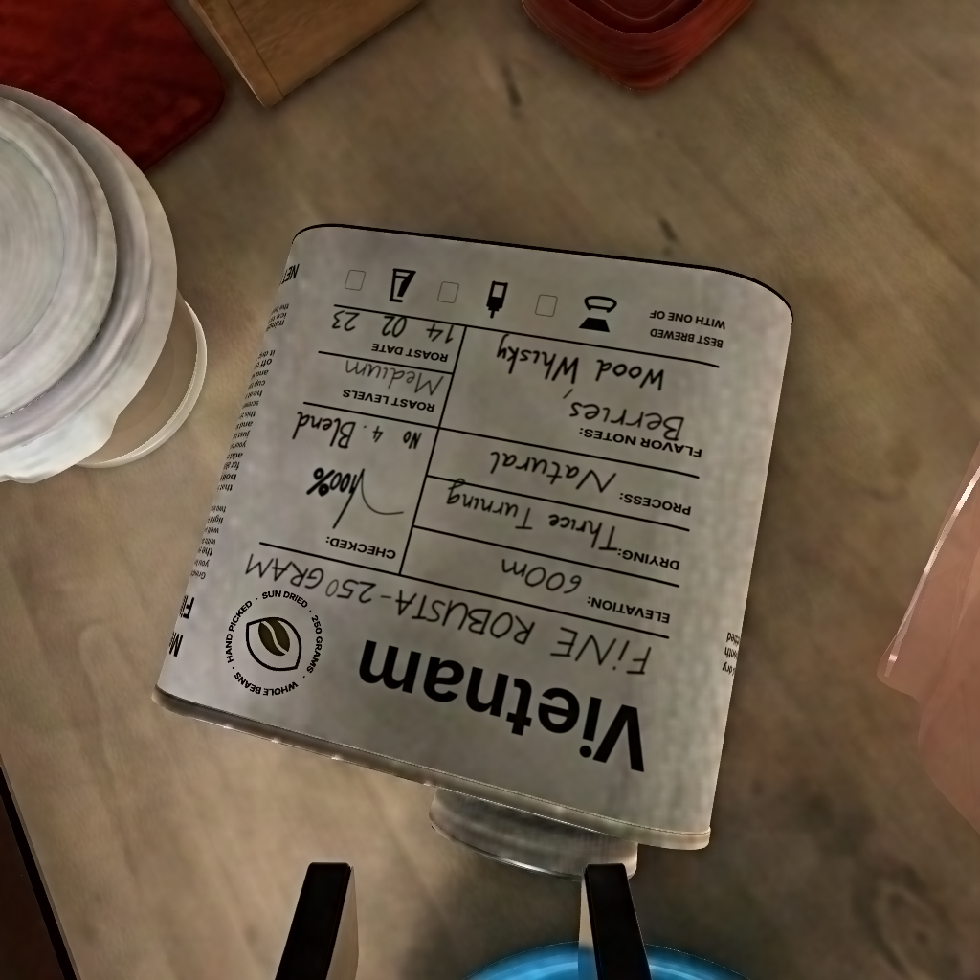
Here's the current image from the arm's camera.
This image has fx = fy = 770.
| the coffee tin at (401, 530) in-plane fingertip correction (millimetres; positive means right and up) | [-13, 57] |
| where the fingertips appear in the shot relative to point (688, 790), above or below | below |
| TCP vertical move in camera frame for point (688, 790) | up |
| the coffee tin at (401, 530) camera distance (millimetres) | 148 |
